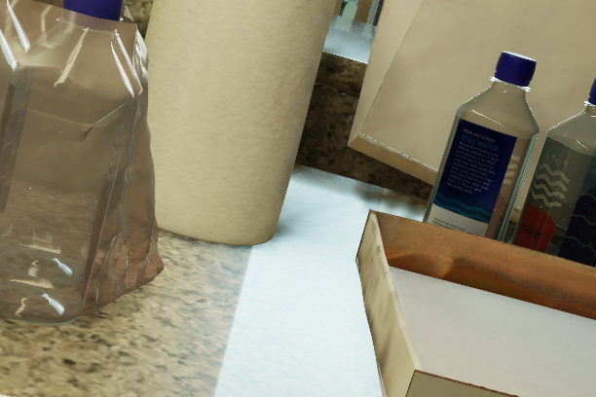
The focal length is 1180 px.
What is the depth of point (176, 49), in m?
0.826
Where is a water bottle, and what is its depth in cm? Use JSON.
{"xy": [487, 157], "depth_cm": 92.8}
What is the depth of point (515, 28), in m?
1.009
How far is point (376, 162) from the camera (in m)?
1.196
